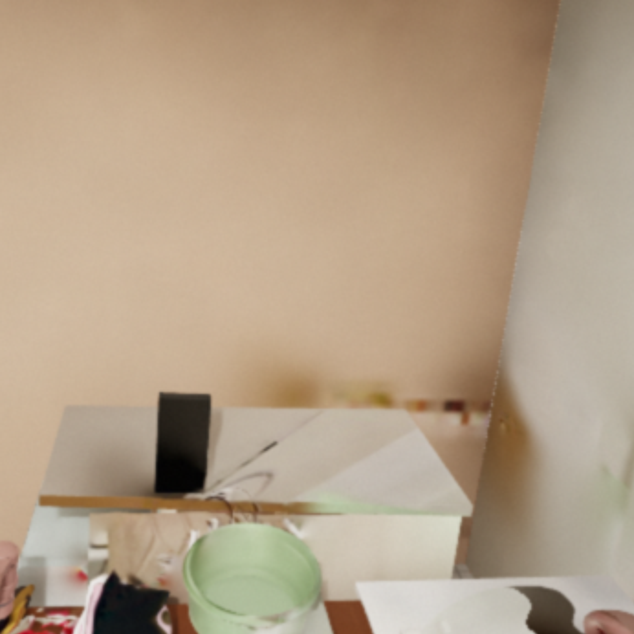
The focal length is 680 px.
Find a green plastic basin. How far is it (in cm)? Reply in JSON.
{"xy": [273, 579], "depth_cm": 155.6}
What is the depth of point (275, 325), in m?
2.78
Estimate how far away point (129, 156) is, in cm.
255.4
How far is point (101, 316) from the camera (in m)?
2.68
